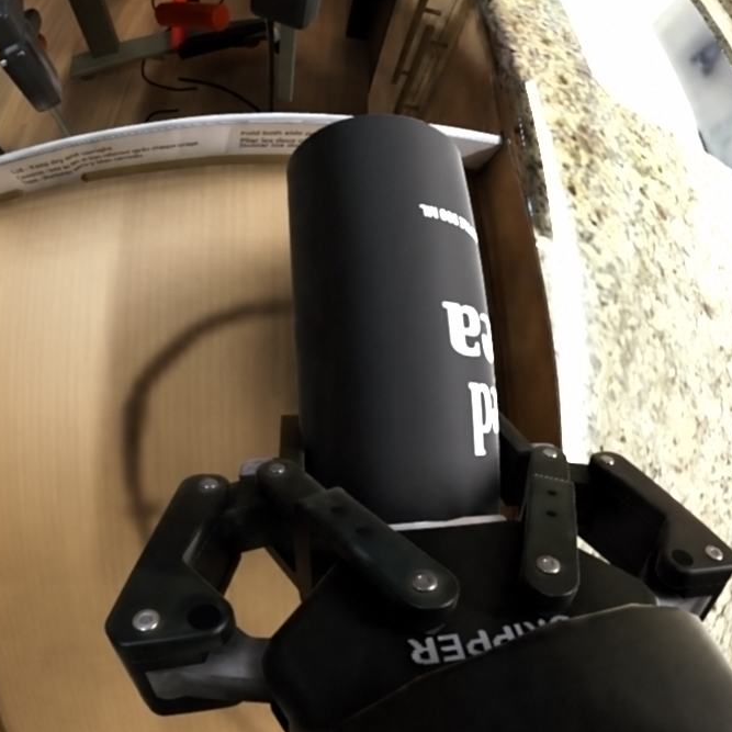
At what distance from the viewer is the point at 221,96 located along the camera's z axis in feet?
3.885

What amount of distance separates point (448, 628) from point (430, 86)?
70.3cm

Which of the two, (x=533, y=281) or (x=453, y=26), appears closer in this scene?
(x=533, y=281)

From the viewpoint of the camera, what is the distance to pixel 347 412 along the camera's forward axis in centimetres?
12.7

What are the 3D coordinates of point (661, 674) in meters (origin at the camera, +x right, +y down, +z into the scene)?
(0.032, 0.029, 0.032)

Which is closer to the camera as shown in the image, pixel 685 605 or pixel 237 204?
pixel 685 605

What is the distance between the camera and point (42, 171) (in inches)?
7.55

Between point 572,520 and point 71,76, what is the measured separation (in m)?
1.661

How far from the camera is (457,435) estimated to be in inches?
4.88

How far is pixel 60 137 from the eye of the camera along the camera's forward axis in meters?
1.066

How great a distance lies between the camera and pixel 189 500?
10.1 cm

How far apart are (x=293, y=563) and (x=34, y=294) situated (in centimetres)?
20.3

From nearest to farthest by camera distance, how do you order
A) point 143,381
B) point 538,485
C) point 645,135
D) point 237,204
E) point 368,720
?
point 368,720
point 538,485
point 143,381
point 237,204
point 645,135

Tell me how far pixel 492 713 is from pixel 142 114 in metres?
1.522

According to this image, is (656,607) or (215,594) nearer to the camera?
(656,607)

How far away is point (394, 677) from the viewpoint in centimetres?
6.0

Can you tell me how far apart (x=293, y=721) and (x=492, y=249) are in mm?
241

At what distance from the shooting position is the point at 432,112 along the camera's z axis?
1.908ft

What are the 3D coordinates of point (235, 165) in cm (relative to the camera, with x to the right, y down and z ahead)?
(-6.8, -11.4, 22.9)

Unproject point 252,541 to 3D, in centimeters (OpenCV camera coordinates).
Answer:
(-3.0, 4.7, 11.3)

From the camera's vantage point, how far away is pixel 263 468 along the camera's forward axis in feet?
0.387

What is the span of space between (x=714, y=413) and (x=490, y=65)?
12.66 inches

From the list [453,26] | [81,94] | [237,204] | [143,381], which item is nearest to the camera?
[143,381]
